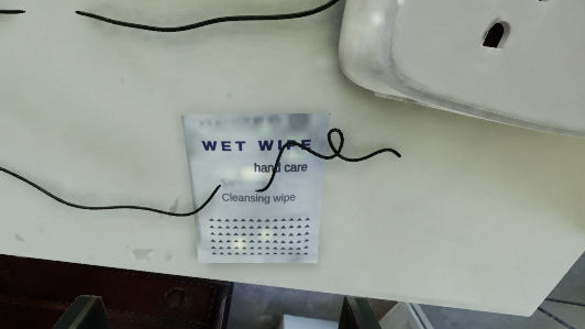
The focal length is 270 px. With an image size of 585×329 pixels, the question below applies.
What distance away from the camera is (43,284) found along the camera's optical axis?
2.098ft

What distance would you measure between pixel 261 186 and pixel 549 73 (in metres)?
0.099

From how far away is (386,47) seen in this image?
0.259ft

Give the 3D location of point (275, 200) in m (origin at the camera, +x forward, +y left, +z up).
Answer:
(0.130, 0.011, -0.019)

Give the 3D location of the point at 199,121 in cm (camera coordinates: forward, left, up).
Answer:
(11.5, 4.4, 1.8)

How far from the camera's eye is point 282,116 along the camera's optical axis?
0.119 metres

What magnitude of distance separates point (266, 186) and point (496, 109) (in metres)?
0.083

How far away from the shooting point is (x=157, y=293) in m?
0.724

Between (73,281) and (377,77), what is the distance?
99.2 cm

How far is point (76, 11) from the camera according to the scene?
3.81 inches

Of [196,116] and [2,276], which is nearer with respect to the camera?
[196,116]

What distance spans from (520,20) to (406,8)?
0.029 metres

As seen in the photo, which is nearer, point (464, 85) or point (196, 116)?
point (464, 85)

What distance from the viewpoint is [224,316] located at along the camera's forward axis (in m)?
0.878

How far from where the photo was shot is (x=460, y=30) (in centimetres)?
7.8

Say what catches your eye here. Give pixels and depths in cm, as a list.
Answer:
- dresser drawer [15, 328]: 51.7 cm

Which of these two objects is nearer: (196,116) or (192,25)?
(192,25)

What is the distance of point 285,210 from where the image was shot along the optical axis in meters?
0.133
